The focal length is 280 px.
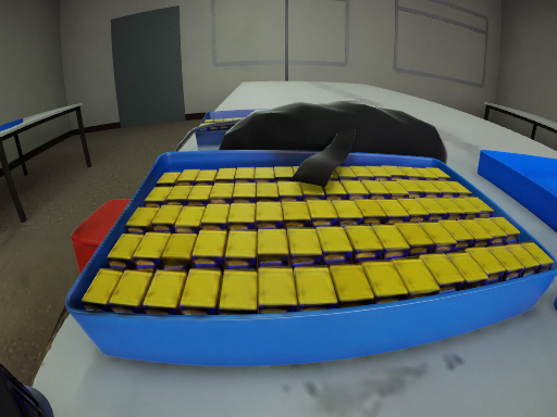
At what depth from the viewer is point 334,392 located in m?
0.119

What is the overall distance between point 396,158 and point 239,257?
8.98 inches

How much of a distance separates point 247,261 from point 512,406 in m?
0.177

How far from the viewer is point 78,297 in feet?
0.396

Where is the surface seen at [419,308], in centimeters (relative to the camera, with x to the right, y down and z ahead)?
(6.8, 4.9, 12.0)

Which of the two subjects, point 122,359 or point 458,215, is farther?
point 458,215

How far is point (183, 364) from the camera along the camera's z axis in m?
0.130

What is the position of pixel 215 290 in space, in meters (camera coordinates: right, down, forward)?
(-0.030, 0.039, 0.129)

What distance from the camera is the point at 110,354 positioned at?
12.6 centimetres

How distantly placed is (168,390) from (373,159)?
0.933ft

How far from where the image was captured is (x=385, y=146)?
31.9cm

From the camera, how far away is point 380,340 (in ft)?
0.421

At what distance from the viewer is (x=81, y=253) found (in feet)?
2.277

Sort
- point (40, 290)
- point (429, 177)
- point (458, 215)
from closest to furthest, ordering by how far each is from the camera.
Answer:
point (458, 215)
point (429, 177)
point (40, 290)

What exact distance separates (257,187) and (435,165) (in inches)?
8.53

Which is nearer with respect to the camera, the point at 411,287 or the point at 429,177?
the point at 411,287

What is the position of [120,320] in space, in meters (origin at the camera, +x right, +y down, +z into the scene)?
(-0.073, 0.052, 0.110)

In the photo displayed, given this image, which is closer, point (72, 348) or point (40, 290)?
point (72, 348)

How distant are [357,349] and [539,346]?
136 millimetres

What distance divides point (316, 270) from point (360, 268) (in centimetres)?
2.4

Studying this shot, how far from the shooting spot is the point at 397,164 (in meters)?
0.301

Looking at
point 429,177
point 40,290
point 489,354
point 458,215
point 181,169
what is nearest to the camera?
point 489,354

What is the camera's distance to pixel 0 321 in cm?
81.3
